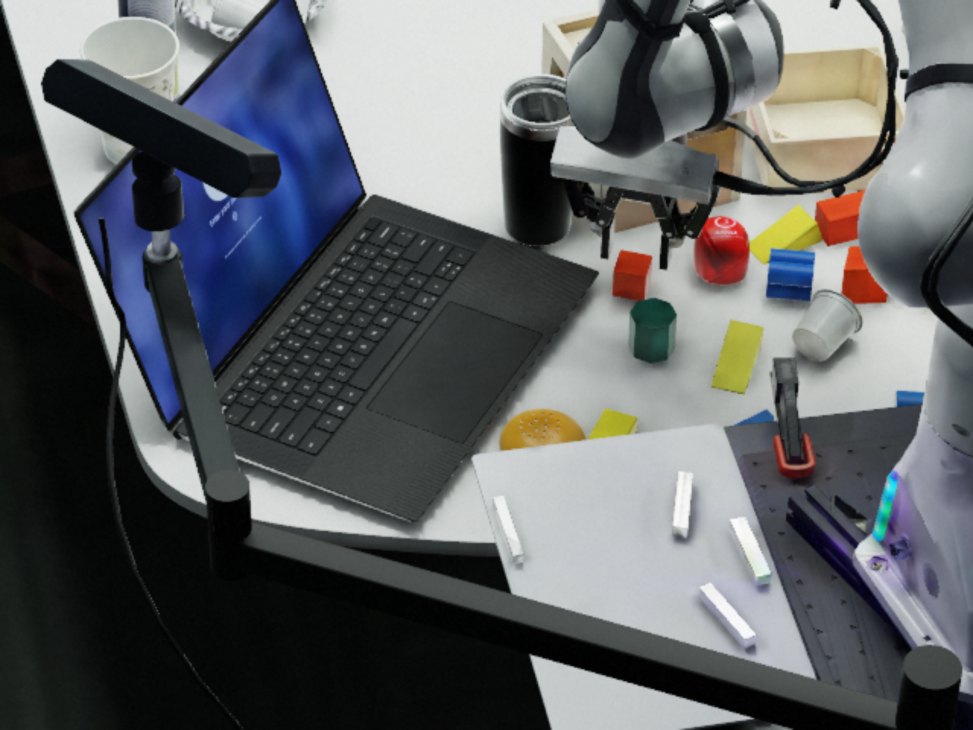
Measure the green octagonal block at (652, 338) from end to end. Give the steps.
Actual size: about 5.6 cm
Endpoints: (652, 298), (652, 363)
Apparent size = 363 - 298 = 65 px
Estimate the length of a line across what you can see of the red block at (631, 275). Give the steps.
Actual size: about 4.0 cm
Endpoints: (627, 298), (636, 252)
Apparent size = sqrt((636 - 627)^2 + (298 - 252)^2) = 47 px
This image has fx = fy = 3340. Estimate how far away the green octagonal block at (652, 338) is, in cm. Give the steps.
Depth = focal length * actual size / apparent size = 3340 * 5.6 / 65 = 287.8 cm
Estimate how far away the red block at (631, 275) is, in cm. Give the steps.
Depth = focal length * actual size / apparent size = 3340 * 4.0 / 47 = 284.3 cm
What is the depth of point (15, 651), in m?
3.525
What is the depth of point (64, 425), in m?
3.776
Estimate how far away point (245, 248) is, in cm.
284.3
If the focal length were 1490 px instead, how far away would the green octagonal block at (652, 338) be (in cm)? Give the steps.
Depth = focal length * actual size / apparent size = 1490 * 5.6 / 65 = 128.4 cm
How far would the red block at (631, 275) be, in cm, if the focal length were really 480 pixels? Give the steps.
Depth = focal length * actual size / apparent size = 480 * 4.0 / 47 = 40.9 cm
